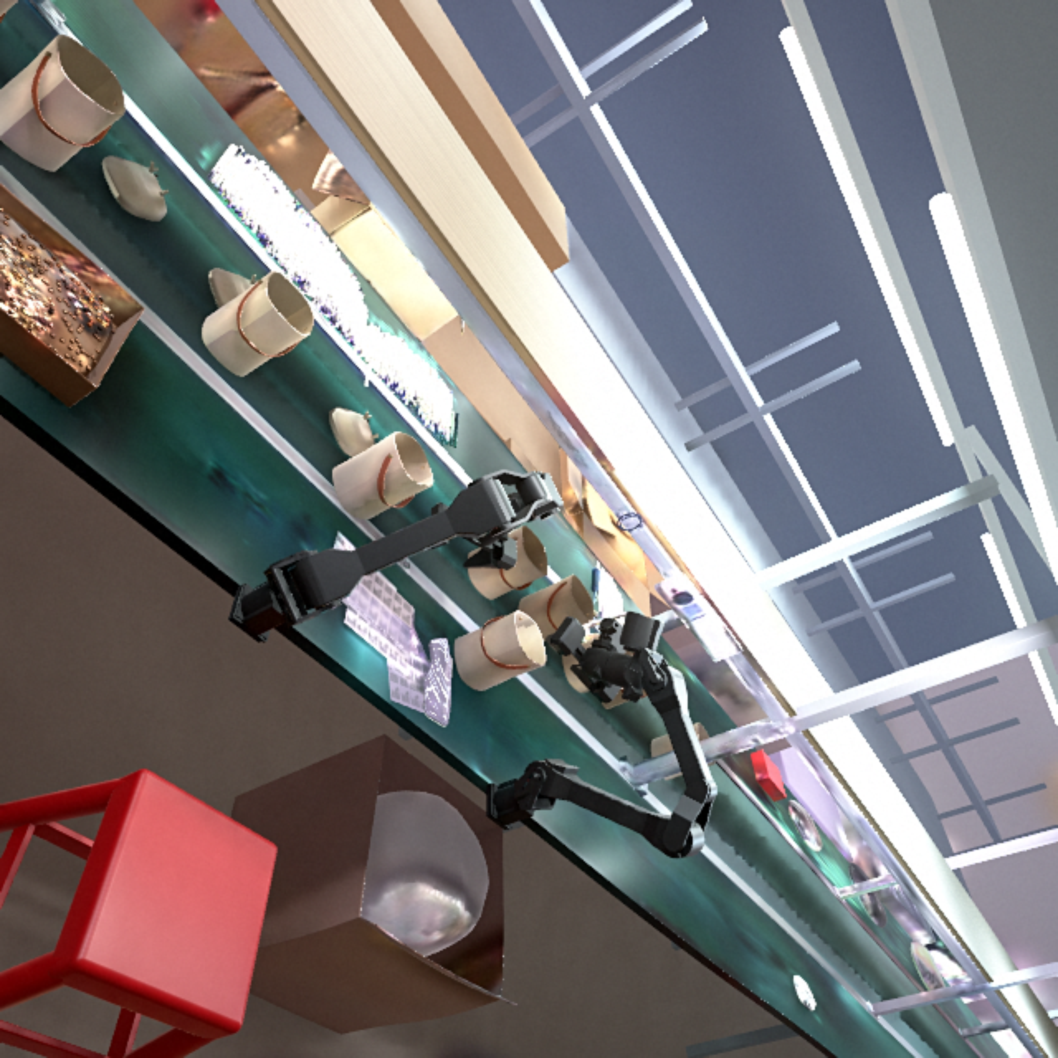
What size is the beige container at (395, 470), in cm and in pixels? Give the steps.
Real span ≈ 17.8 cm
Edge pixels: (340, 503), (424, 454)
Span in the image = sqrt((424 - 340)^2 + (503 - 454)^2) = 97 px
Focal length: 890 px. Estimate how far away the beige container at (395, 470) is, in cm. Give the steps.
Distance from the camera = focal length * real span / span in the image = 890 * 17.8 / 97 = 163.3 cm
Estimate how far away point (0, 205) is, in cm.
113.0
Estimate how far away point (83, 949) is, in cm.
115.4
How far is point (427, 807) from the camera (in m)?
1.89
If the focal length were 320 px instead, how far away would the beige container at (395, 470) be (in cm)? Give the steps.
Distance from the camera = focal length * real span / span in the image = 320 * 17.8 / 97 = 58.7 cm
